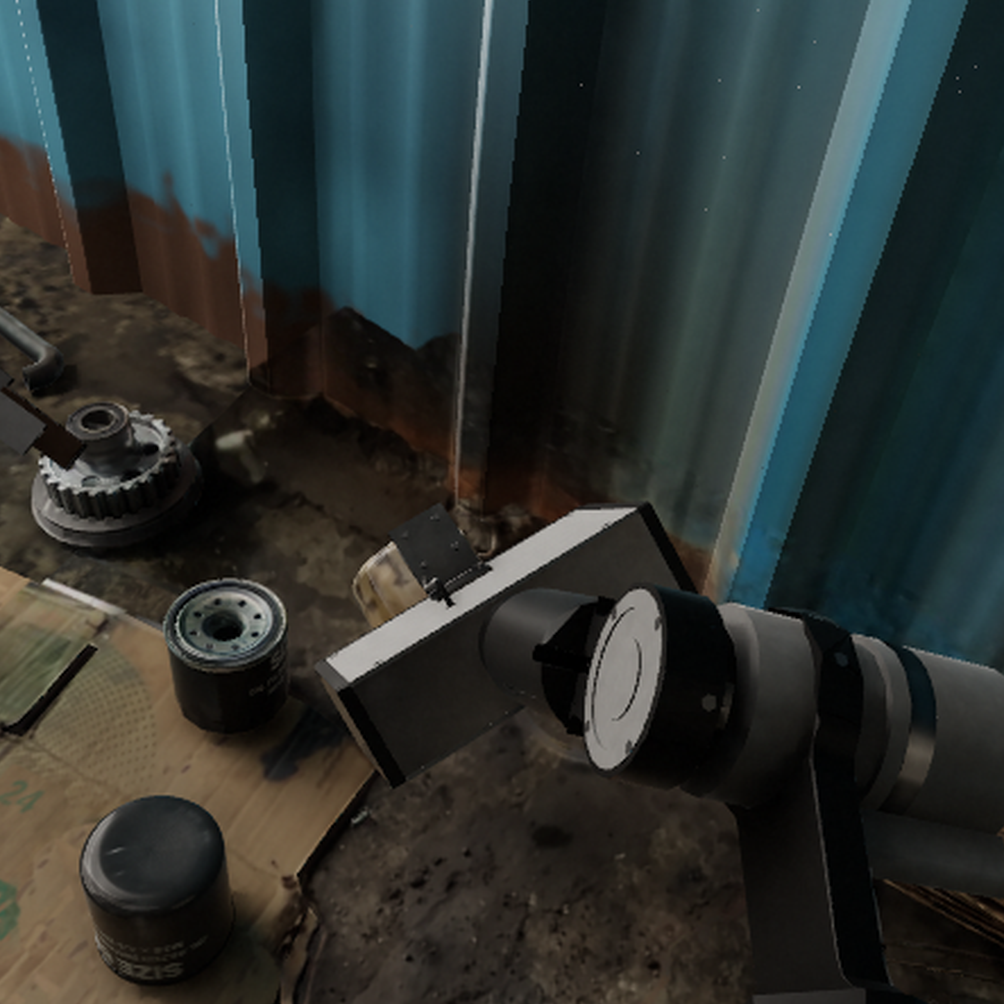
is the black oil filter at pixel (152,912) over 2.6 centimeters wide
=> yes
What is the direct line distance between the grey gear pulley at pixel (114,508) and the black oil filter at pixel (152,912)? (Unit: centimeters)
=> 32.2
Guess the length of the black oil filter at pixel (152,912). (Unit: centimeters)
=> 9.1
